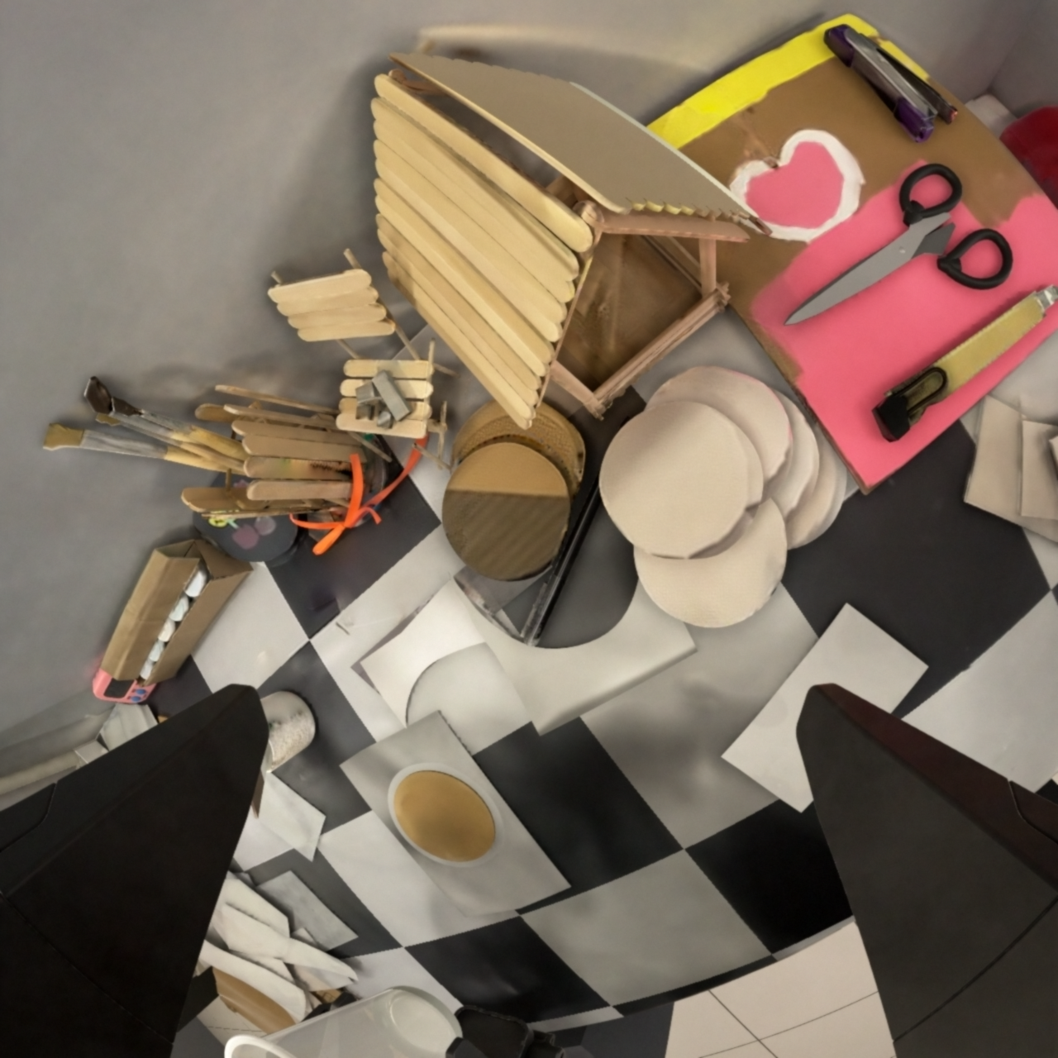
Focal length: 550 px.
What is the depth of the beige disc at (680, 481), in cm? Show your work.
Real span ≈ 7.9 cm
Edges: (624, 425), (738, 539)
Apparent span = √((738 - 624)² + (539 - 425)²) = 161 px
Distance from the camera = focal length · real span / apparent span = 550 · 7.9 / 161 = 27.0 cm
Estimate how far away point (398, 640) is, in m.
0.339
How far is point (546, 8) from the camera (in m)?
0.158
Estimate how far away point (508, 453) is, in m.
0.292
